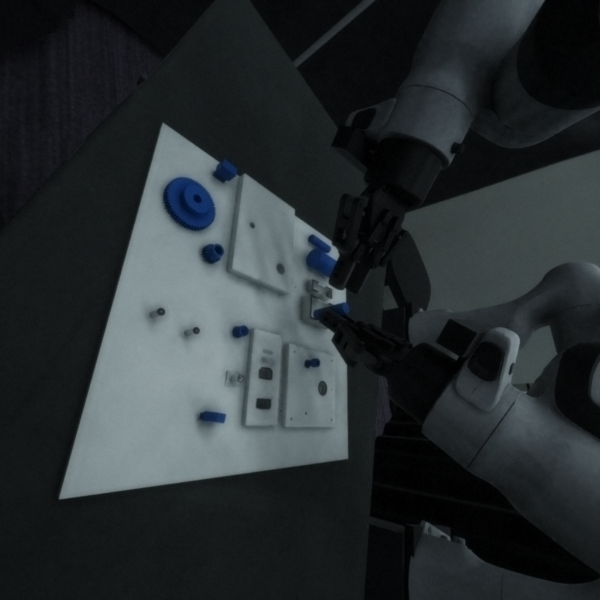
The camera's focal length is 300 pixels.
Is the large blue cylinder seen at (315, 256) nearer the camera than the large blue gear seen at (188, 202), or is it the reverse? The large blue gear
how far is the blue block seen at (226, 169) from the large blue gear seen at (188, 202) in real life
In cm, please. 8.1 cm
Which is the more faraway one, the blue block seen at (226, 169) or point (133, 268)? The blue block seen at (226, 169)
Compare the depth of point (469, 505) and point (527, 536); which is closer to the camera? Point (527, 536)
At what distance from the camera does point (286, 96) appear in cm? 58.9 cm
Judging by depth only, is point (373, 414) nearer to the viewer than point (157, 350)? (yes/no) No
Please tell me the depth of point (519, 431) as seen from the camera. In cm, please. 23.8 cm
